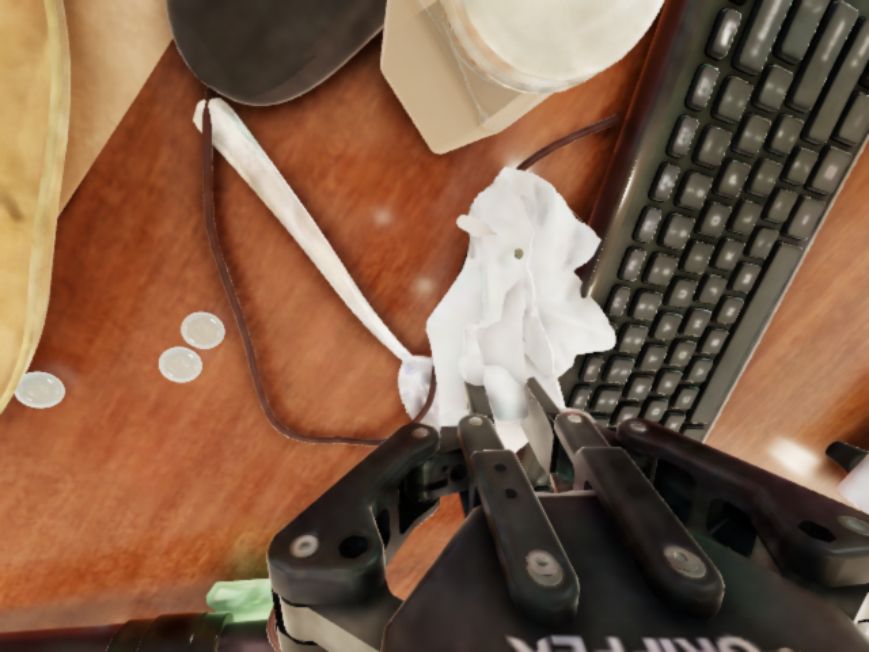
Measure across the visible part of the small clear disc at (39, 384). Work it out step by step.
Physical span ≈ 1.7 cm
Edges: (39, 372), (39, 407)
Span in the image = 407 - 372 = 35 px
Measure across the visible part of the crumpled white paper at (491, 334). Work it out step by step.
Physical span ≈ 10.3 cm
Edges: (438, 400), (584, 222)
Span in the image = sqrt((584 - 438)^2 + (400 - 222)^2) = 230 px
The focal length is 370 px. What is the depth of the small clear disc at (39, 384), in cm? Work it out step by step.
Depth = focal length * physical span / span in the image = 370 * 1.7 / 35 = 18.0 cm
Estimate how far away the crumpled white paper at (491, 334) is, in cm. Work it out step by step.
Depth = focal length * physical span / span in the image = 370 * 10.3 / 230 = 16.6 cm
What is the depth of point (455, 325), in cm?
15.6
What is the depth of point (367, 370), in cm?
20.3
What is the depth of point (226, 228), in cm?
16.6
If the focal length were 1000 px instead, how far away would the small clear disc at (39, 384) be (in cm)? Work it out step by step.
Depth = focal length * physical span / span in the image = 1000 * 1.7 / 35 = 48.6 cm
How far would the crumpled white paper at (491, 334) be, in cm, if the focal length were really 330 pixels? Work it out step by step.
Depth = focal length * physical span / span in the image = 330 * 10.3 / 230 = 14.8 cm
